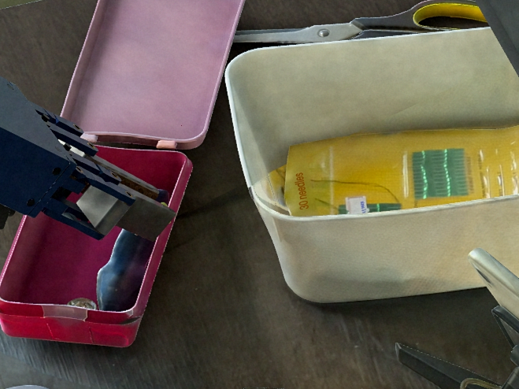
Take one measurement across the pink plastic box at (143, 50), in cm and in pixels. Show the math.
Real size ≈ 9.2 cm
Edge pixels: (86, 34), (222, 74)
Apparent size = sqrt((222 - 86)^2 + (74 - 34)^2) = 142 px
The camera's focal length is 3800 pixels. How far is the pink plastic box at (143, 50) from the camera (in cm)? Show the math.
Distance = focal length * real size / apparent size = 3800 * 9.2 / 142 = 246.2 cm
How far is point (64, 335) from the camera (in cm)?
219.3
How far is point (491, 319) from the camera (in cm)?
220.0
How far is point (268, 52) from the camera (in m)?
2.264
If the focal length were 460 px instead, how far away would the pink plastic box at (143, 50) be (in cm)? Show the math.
Distance = focal length * real size / apparent size = 460 * 9.2 / 142 = 29.8 cm
